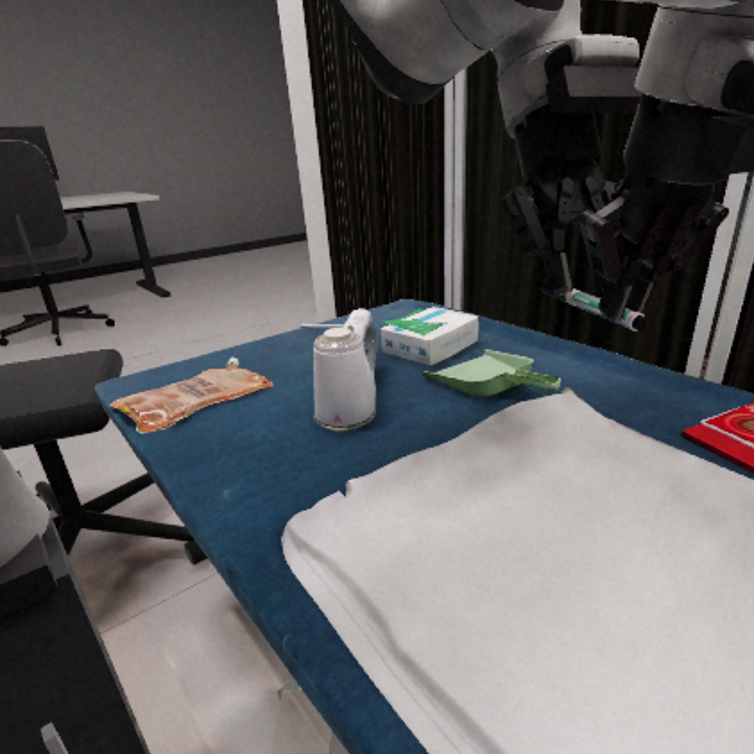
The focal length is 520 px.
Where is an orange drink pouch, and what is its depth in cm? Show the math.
Position in the image: (192, 394)
Endpoints: (130, 417), (259, 375)
Span in the image = √((259 - 130)² + (417 - 375)²) = 136 px
Physical span ≈ 17.3 cm
Depth = focal length · physical span / span in the image = 520 · 17.3 / 136 = 66.1 cm
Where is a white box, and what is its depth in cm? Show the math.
Position in the image: (436, 351)
Endpoints: (387, 354), (478, 317)
Span in the image = √((478 - 387)² + (354 - 317)²) = 98 px
Physical span ≈ 15.8 cm
Depth = focal length · physical span / span in the image = 520 · 15.8 / 98 = 83.8 cm
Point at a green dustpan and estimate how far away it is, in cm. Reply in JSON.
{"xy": [495, 369], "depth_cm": 73.7}
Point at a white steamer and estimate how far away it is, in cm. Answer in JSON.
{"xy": [353, 400], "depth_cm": 59.6}
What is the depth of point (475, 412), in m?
0.631
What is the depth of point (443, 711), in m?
0.302
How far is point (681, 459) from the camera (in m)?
0.513
